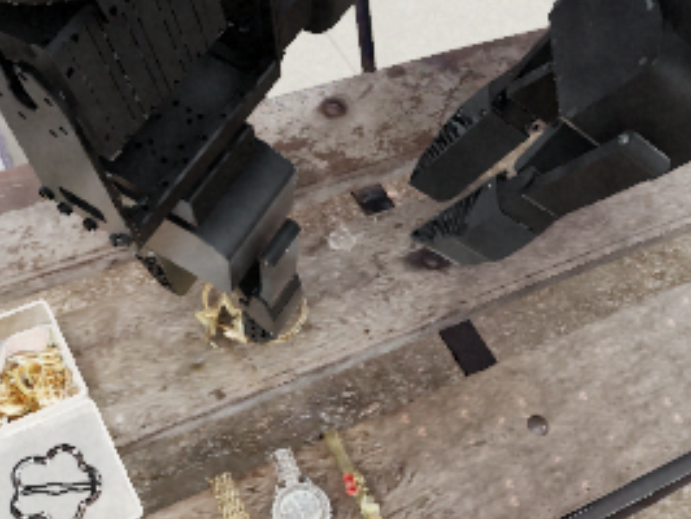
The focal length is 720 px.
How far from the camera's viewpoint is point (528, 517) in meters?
0.414

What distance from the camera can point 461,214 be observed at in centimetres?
34.8

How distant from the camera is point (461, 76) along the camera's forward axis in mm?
643

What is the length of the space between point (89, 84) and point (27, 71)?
16mm

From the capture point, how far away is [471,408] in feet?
1.480

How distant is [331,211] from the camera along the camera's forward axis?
1157mm

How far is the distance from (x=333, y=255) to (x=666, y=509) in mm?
663

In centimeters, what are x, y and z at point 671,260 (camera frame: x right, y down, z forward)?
(51.8, 0.8, 117.5)

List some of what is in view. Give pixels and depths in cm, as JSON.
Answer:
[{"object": "silver watch", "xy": [310, 517], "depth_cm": 38.9}]

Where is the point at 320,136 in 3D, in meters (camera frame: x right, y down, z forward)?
(-0.021, -0.094, 0.577)

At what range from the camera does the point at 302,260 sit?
502mm

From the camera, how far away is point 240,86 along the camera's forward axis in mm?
286

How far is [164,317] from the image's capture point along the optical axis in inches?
18.11
